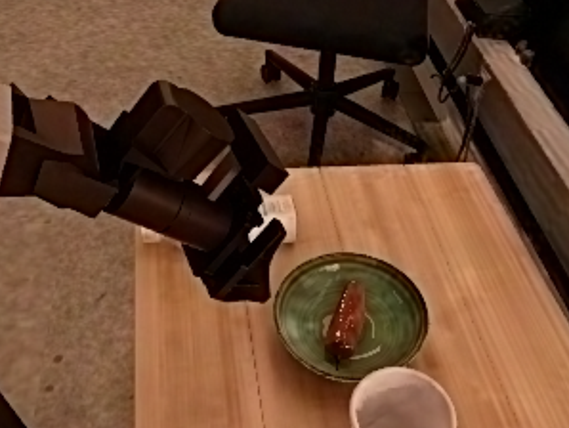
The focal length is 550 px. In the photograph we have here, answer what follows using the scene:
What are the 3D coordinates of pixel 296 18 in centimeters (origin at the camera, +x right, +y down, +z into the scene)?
(3.4, -42.9, 131.1)

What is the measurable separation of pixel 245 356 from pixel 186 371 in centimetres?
7.4

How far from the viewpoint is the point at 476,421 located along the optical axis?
62.8cm

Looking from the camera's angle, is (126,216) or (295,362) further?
(295,362)

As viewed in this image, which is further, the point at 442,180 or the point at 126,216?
the point at 442,180

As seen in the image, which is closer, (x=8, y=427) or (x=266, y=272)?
(x=266, y=272)

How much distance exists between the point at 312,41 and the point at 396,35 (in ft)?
0.62

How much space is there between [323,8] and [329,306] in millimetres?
847

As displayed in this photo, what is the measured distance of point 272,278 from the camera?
78.6 cm

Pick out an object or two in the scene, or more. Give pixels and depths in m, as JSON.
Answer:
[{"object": "red pepper", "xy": [354, 306], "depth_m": 0.698}]

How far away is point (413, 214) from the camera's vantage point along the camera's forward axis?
35.30 inches

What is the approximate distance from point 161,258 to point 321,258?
0.762 ft

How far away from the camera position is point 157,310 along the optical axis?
0.74m

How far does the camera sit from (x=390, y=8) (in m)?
1.37

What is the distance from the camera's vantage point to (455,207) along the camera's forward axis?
36.04 inches

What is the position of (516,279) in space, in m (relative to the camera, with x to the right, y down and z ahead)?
(0.353, 0.098, 0.801)

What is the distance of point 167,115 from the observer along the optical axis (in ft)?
1.45

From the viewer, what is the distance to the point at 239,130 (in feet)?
1.71
